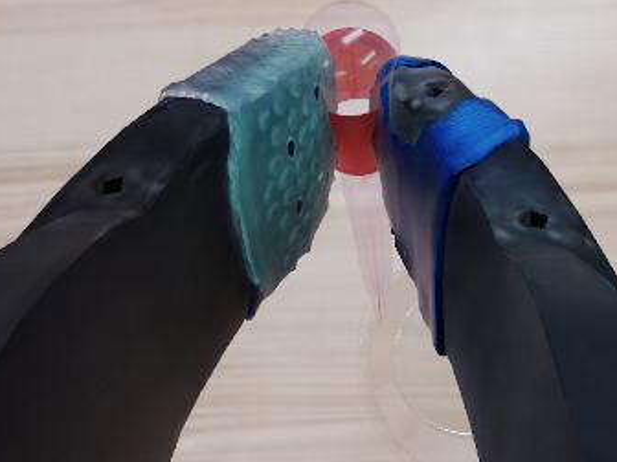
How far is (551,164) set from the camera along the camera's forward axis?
0.361m

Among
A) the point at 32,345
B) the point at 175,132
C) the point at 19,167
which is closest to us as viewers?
the point at 32,345

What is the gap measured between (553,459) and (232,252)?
0.155 feet

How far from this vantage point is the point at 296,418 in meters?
0.363

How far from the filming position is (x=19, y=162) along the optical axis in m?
0.390

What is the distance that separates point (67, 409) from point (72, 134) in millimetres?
330

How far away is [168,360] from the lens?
0.091m

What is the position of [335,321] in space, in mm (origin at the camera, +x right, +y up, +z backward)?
(11, -36, -365)

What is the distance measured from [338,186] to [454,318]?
27.7 centimetres

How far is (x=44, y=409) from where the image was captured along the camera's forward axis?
0.069 m

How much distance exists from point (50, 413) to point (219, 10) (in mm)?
334

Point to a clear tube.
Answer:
(351, 74)

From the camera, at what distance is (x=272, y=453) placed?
1.190ft

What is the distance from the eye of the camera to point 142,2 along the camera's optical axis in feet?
1.283

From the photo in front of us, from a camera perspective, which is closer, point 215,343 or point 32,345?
point 32,345

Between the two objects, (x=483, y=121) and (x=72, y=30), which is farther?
(x=72, y=30)

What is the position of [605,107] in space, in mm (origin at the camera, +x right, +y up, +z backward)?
(120, 50, -361)

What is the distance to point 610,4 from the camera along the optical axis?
0.365 m
